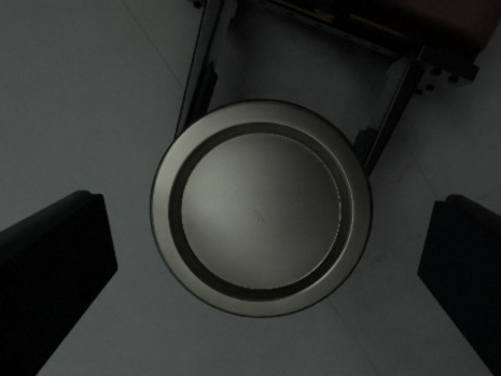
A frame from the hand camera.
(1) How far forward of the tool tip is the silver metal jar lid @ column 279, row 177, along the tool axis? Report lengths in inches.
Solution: Approx. 1.0 in.
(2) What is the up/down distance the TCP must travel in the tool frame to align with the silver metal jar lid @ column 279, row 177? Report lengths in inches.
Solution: Should be 0.3 in up.
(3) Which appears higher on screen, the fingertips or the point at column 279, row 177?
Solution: The point at column 279, row 177 is higher in the image.
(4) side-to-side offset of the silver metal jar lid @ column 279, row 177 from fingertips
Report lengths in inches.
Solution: Close to 0.2 in to the right.
